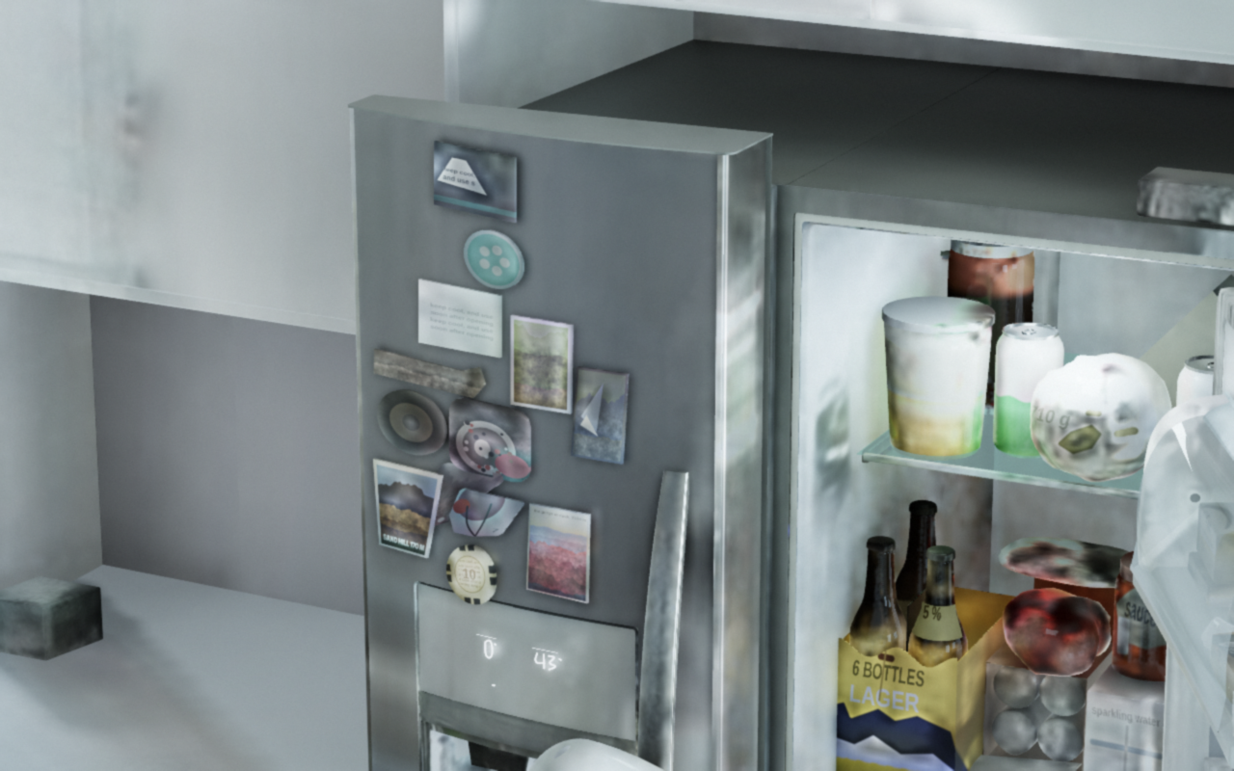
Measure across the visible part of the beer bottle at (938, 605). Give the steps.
True size ≈ 11.6 cm
Opposite edges: (938, 545), (938, 664)
Apparent size = 664 - 545 = 119 px
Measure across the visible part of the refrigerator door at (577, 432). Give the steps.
True size ≈ 41.7 cm
Opposite edges: (358, 432), (774, 432)
Apparent size = 774 - 358 = 416 px
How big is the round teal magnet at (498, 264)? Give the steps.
True size ≈ 6.4 cm
Opposite edges: (470, 236), (517, 283)
Apparent size = sqrt((517 - 470)^2 + (283 - 236)^2) = 66 px
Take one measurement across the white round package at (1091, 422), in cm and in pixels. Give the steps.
True size ≈ 12.5 cm
Opposite edges: (1068, 472), (1124, 354)
Apparent size = sqrt((1124 - 1068)^2 + (472 - 354)^2) = 131 px
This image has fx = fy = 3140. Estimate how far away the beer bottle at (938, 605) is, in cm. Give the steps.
Distance = focal length * true size / apparent size = 3140 * 11.6 / 119 = 306.1 cm
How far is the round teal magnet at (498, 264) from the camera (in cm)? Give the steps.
Distance = focal length * true size / apparent size = 3140 * 6.4 / 66 = 304.5 cm
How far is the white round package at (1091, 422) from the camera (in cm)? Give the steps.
Distance = focal length * true size / apparent size = 3140 * 12.5 / 131 = 299.6 cm
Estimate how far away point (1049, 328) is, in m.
3.066
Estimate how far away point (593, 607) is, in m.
2.962
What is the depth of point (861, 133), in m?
3.101
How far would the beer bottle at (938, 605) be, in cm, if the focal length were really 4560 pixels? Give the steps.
Distance = focal length * true size / apparent size = 4560 * 11.6 / 119 = 444.5 cm
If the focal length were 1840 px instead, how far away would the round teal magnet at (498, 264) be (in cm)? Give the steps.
Distance = focal length * true size / apparent size = 1840 * 6.4 / 66 = 178.4 cm
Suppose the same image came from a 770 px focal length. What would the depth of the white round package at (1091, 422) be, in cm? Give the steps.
Distance = focal length * true size / apparent size = 770 * 12.5 / 131 = 73.5 cm
